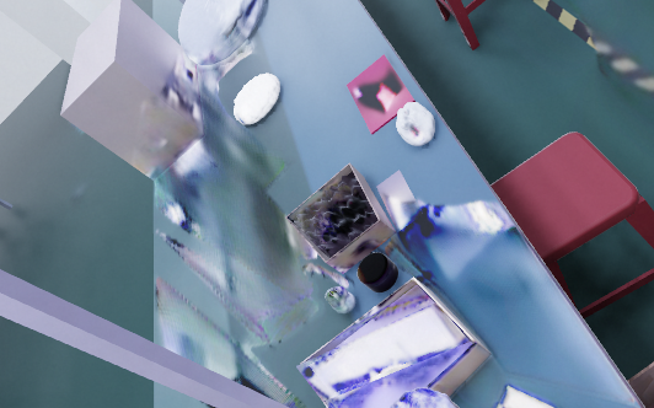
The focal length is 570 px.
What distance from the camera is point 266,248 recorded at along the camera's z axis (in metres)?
1.563

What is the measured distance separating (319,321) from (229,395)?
0.587 m

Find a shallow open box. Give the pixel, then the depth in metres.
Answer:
[480, 352], 0.973 metres

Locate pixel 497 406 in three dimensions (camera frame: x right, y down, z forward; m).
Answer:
(0.282, 0.336, 0.946)

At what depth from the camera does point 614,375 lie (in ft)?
2.847

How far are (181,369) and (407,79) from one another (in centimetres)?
112.7

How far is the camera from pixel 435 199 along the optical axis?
50.44 inches

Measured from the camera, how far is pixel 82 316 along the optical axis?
59.5cm

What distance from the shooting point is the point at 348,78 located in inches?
69.69

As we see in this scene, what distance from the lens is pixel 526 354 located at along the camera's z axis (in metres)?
0.965

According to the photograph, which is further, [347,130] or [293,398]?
[347,130]

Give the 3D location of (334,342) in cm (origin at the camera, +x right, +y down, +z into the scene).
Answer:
(1.6, 28.0, 114.5)

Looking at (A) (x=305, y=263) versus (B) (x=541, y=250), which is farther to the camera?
(A) (x=305, y=263)

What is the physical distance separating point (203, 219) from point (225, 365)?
59.0cm

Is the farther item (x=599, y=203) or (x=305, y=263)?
(x=305, y=263)

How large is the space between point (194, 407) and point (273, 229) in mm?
513

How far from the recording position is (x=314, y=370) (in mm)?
1109

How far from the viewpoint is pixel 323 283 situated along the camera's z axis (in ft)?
4.438

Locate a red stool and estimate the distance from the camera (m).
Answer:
[550, 194], 1.375 m
